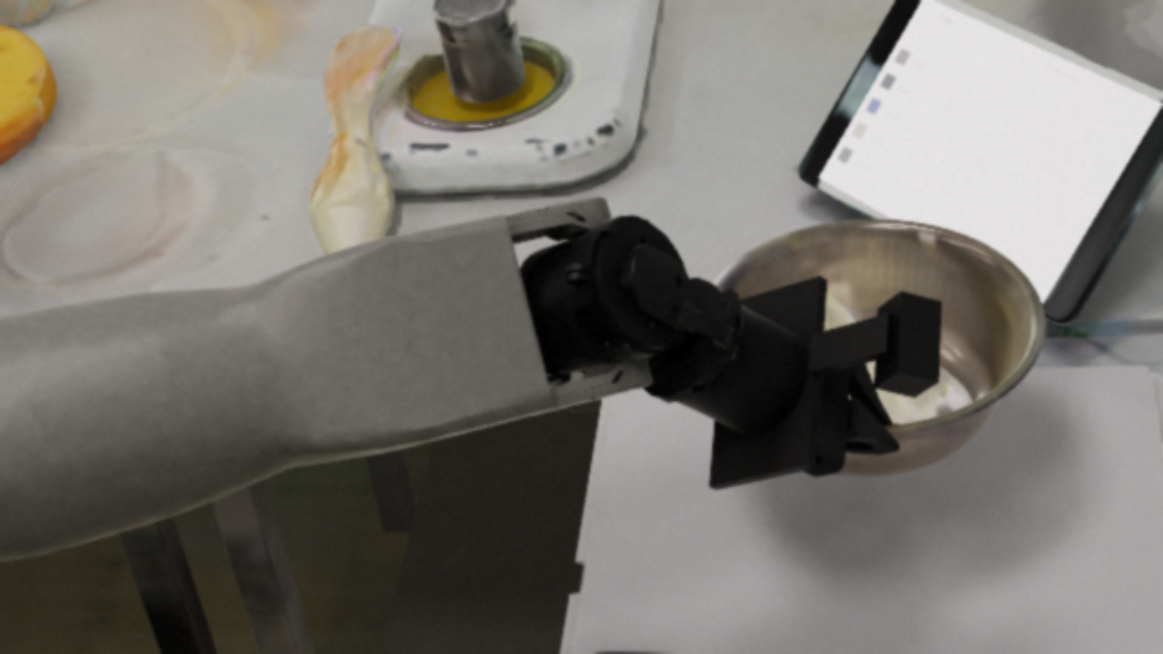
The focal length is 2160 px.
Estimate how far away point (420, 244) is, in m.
0.962
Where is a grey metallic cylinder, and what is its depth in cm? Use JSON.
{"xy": [469, 80], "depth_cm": 160.3}
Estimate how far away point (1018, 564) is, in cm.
121.8
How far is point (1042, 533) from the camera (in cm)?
123.5
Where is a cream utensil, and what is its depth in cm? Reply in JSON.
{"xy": [360, 189], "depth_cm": 154.5}
